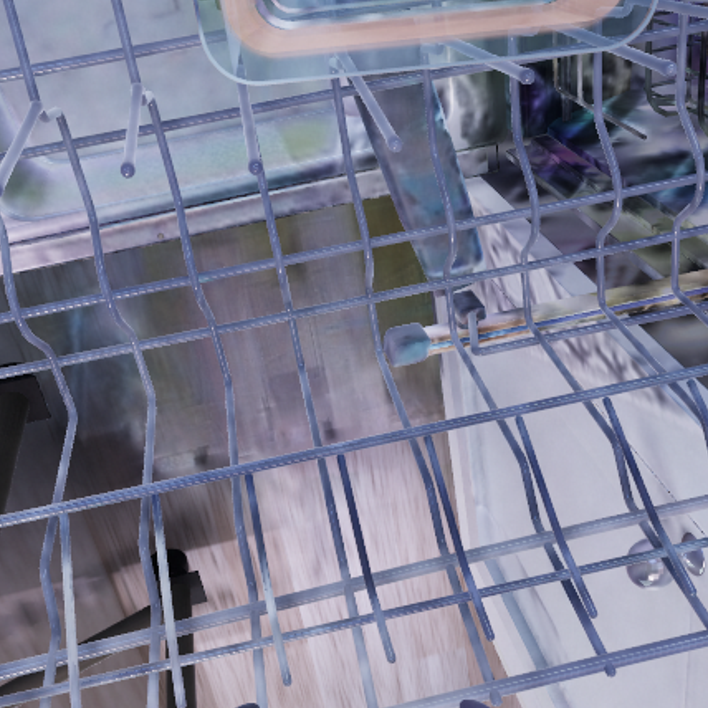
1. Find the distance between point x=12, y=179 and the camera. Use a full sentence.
The estimated depth of point x=12, y=179 from the camera is 66.8 centimetres.
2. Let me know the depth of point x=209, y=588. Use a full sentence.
The camera sees point x=209, y=588 at a depth of 119.2 centimetres.
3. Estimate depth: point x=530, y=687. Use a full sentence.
The z-distance from the camera to point x=530, y=687 is 24.0 centimetres.
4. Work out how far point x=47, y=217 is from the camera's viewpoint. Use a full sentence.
The picture puts point x=47, y=217 at a depth of 67.0 centimetres.
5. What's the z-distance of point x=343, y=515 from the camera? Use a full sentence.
Point x=343, y=515 is at a depth of 117.8 centimetres.
